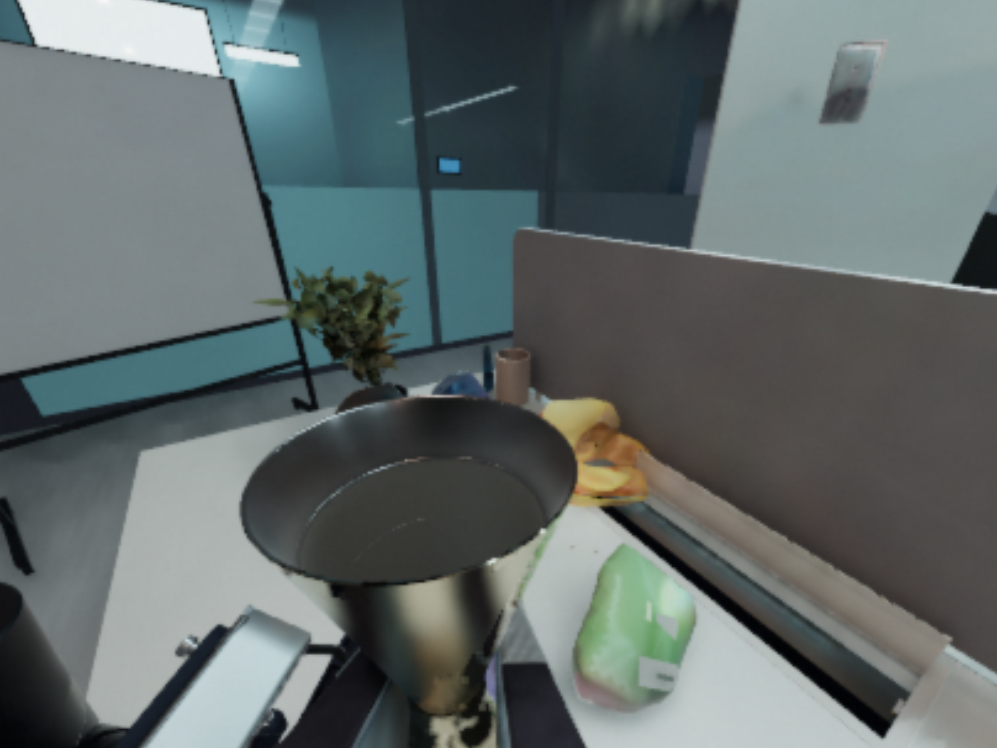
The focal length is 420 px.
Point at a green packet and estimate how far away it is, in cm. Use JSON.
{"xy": [630, 623], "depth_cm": 38.4}
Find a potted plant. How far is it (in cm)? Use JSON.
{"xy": [364, 349], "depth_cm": 66.2}
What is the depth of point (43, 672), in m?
0.141
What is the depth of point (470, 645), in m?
0.055
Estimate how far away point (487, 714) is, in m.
0.084
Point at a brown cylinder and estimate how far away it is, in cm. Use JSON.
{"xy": [507, 383], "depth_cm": 86.0}
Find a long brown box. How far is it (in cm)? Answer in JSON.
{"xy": [909, 660], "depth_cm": 41.0}
